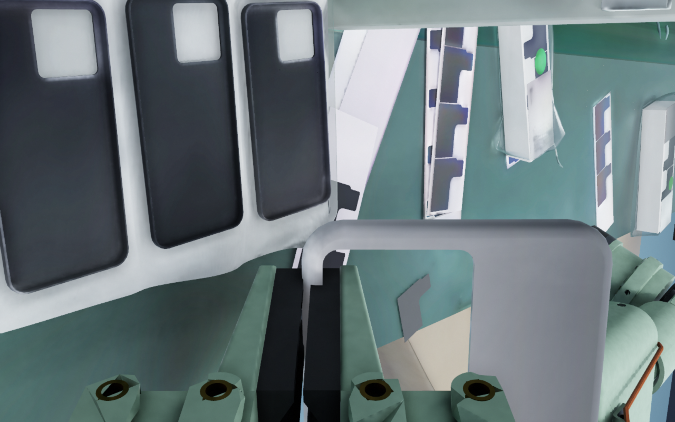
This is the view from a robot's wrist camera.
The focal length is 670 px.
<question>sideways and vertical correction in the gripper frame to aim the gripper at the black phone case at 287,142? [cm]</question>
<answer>3.4 centimeters to the left; 8.4 centimeters down</answer>
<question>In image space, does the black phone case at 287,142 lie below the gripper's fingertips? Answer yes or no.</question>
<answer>No</answer>
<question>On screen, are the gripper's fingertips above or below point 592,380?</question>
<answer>Above</answer>
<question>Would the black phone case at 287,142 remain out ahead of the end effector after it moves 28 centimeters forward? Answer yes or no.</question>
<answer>Yes</answer>
